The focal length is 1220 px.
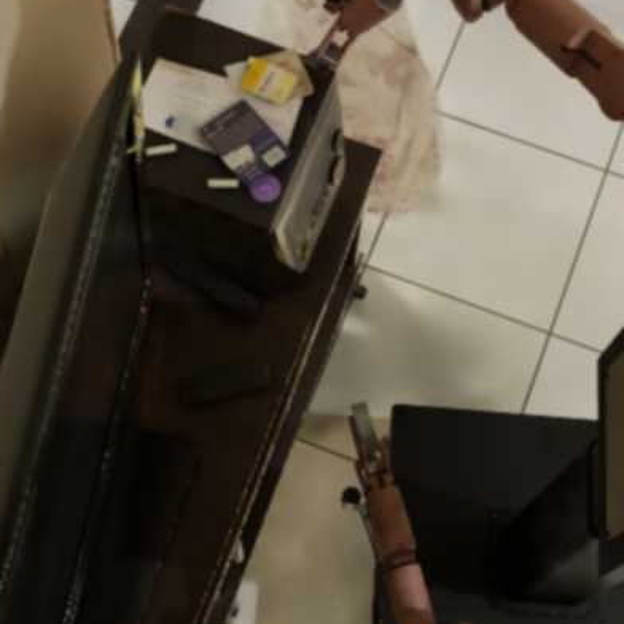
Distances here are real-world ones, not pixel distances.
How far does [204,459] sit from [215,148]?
1.540 ft

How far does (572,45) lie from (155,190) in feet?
2.02

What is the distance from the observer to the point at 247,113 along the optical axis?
1.81 meters

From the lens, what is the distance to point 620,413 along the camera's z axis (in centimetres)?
147.7

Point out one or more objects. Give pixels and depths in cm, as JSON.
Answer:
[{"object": "white paper", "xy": [182, 89], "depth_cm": 183.3}, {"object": "black television", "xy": [70, 588], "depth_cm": 166.2}, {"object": "long black remote", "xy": [171, 263], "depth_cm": 195.8}, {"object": "yellow medicine packet", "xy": [261, 72], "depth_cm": 183.7}, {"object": "blue battery packet", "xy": [237, 129], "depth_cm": 179.7}]

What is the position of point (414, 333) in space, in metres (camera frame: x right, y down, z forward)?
(0.225, 0.048, 2.704)

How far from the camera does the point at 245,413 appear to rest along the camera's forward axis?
189.3cm

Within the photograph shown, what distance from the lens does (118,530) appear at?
180.3 centimetres

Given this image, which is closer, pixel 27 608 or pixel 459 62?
pixel 27 608

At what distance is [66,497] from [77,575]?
0.787ft

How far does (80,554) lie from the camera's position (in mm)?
1681

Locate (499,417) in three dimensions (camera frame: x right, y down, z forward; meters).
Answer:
(0.350, 0.199, 2.306)

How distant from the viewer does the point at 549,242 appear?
2.80 m

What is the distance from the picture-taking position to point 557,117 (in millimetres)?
2923

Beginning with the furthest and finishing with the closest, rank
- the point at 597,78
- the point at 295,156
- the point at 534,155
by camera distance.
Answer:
the point at 534,155, the point at 295,156, the point at 597,78

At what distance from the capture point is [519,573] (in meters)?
2.05

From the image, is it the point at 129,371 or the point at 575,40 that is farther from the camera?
the point at 129,371

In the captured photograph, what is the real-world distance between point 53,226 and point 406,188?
1592 millimetres
